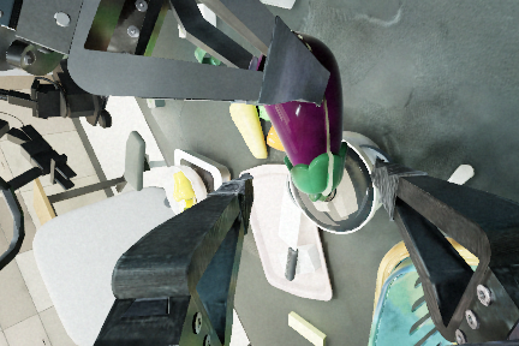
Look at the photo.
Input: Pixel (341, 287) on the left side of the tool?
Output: nope
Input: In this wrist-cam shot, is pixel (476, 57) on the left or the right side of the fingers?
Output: Hmm, right.
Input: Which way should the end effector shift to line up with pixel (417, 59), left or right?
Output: Right, I think.
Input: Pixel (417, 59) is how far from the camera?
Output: 29.1cm.
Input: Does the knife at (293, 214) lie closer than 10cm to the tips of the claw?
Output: nope
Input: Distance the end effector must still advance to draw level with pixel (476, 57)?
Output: Approx. 14.0cm.
